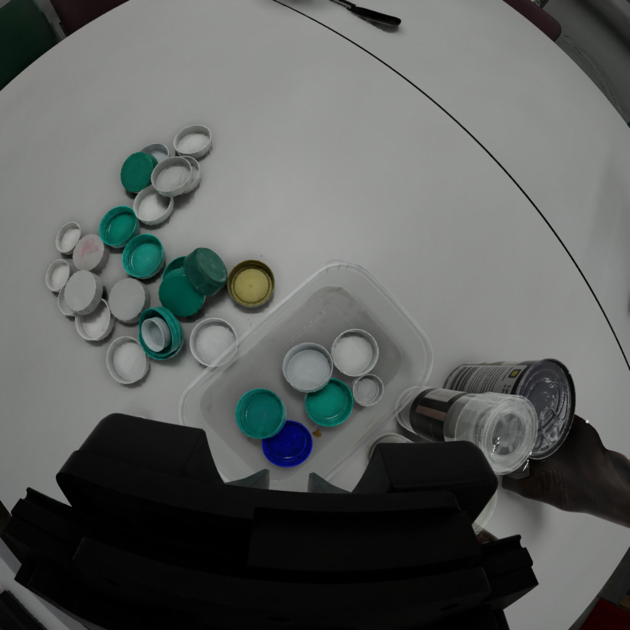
**Which is closer to your fingertips, the teal cap at x=251, y=417 or the gold cap at x=253, y=276?**
teal cap

**need to line the fingers up with the spot at x=562, y=498, which way, left or right?**
right

**Find the offset of the white cap at x=120, y=359 from the fingertip point, expressed in the gripper frame. Report lengths in cm.**
16.0 to the left; 0.2 up; 11.0 forward

**Robot, how far are your fingertips from the spot at x=275, y=463? Report lengths in cm.**
10.4

**What's the planar correction from the current tool axis to the dark green cap at x=213, y=271? Report lengths in cm.**
6.7 to the left; 7.3 up

